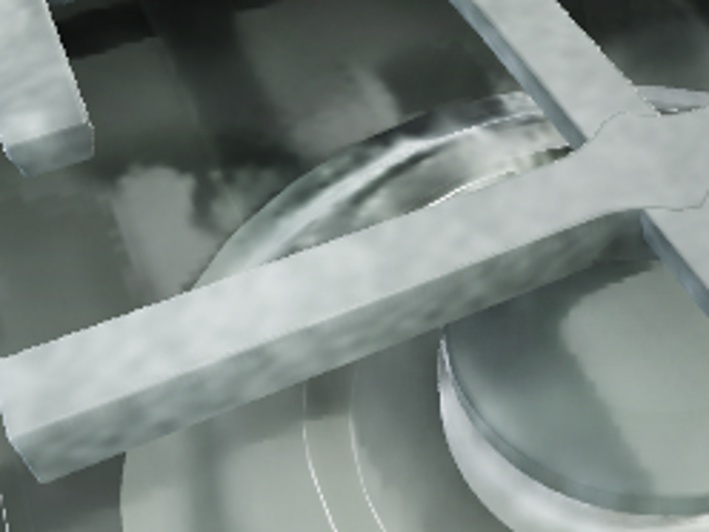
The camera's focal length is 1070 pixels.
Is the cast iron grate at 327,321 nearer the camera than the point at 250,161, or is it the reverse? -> the cast iron grate at 327,321
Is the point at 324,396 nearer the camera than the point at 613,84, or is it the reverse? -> the point at 613,84
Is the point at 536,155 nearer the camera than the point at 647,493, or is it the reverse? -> the point at 647,493
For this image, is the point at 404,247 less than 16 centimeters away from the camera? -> yes
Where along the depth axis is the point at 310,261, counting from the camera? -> 11.7 centimeters
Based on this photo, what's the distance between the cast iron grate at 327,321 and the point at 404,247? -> 1.2 centimeters
